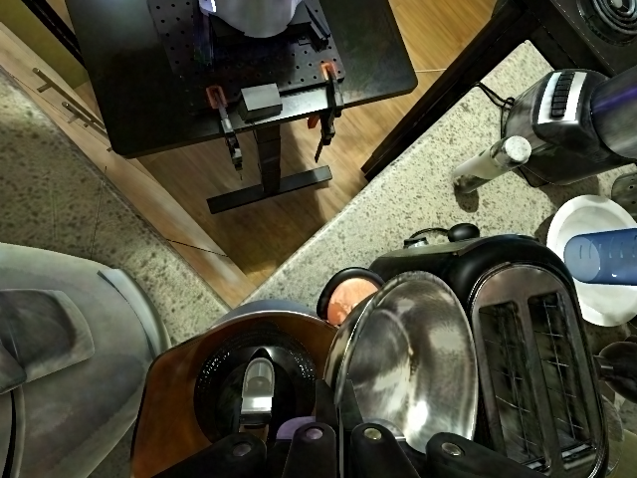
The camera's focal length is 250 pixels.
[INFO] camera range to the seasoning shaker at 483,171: 386 millimeters.
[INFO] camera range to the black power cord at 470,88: 491 millimeters.
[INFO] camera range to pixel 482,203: 450 millimeters.
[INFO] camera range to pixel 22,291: 156 millimeters.
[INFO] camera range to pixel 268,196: 1217 millimeters.
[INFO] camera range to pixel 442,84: 720 millimeters.
